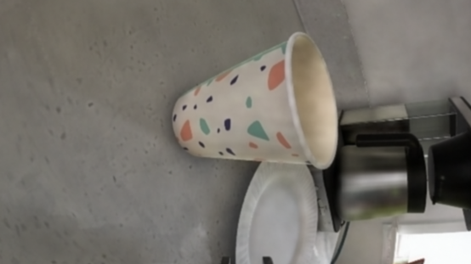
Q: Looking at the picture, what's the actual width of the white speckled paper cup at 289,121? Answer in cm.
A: 6.9
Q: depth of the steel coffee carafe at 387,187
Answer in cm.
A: 34.5
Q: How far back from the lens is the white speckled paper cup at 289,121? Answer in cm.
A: 11.5
